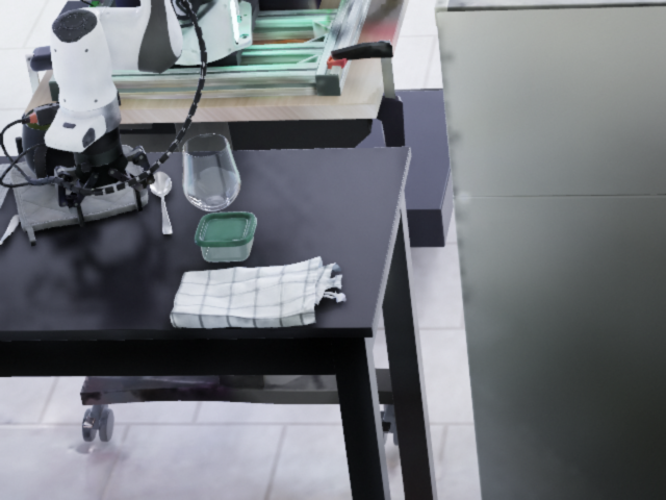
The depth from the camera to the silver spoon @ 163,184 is 12.0 ft.
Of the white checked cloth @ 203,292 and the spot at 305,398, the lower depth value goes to the white checked cloth @ 203,292.
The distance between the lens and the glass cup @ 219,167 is 11.6 ft.
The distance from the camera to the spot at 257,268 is 11.2 ft.
